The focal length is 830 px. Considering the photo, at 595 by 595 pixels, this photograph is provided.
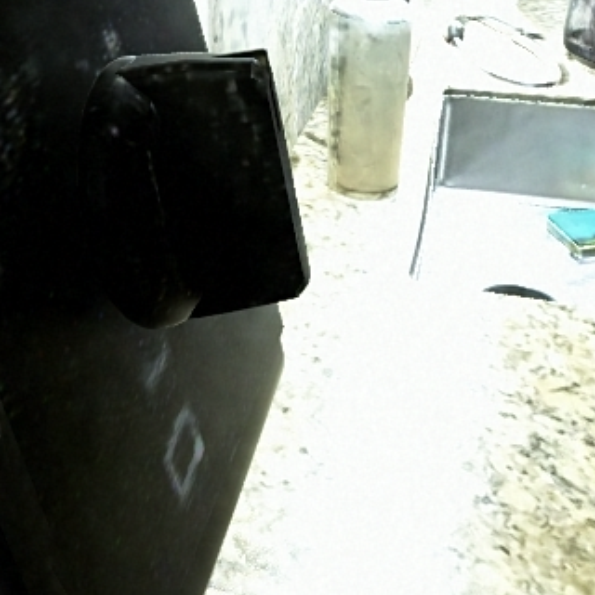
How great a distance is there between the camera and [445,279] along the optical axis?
3.183ft

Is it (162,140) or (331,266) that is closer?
(162,140)

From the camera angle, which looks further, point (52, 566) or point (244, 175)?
point (244, 175)

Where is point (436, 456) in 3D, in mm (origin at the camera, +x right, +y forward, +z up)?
(77, 494, -89)

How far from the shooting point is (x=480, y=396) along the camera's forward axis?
1.781 ft

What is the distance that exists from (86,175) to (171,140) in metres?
0.016

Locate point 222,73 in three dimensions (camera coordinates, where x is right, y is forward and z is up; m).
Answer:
(-0.011, 0.118, 0.033)

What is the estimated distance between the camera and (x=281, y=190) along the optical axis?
0.127 metres

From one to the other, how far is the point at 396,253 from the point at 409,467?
24.9cm

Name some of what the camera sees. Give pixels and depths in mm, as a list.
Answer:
- burner knob [188,212]: 129 mm
- soap bottle [369,125]: 735 mm

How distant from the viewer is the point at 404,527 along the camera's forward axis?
0.448 meters

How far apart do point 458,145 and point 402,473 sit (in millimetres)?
726

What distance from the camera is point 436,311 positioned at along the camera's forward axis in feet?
2.049

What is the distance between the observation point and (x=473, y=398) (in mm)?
541

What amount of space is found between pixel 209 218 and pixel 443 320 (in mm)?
499

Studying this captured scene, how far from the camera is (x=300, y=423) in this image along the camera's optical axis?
1.677 ft

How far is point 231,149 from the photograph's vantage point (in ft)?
0.406

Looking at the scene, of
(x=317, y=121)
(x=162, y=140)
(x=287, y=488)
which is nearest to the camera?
(x=162, y=140)
